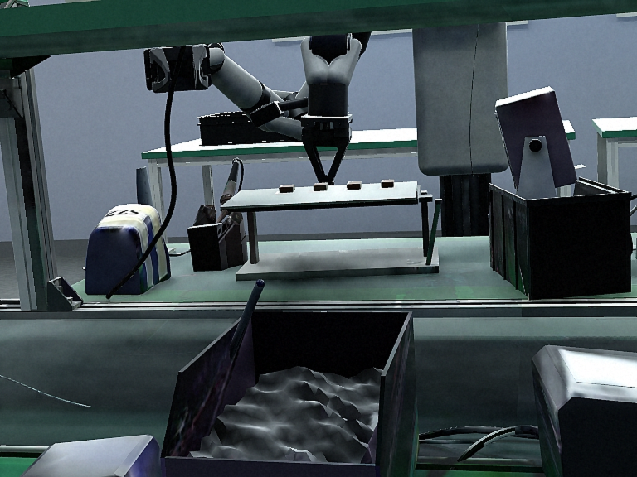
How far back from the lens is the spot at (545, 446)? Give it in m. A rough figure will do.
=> Depth: 0.66 m.
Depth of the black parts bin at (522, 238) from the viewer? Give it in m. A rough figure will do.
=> Depth: 1.20 m.
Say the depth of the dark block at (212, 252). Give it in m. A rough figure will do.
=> 1.49 m or so.
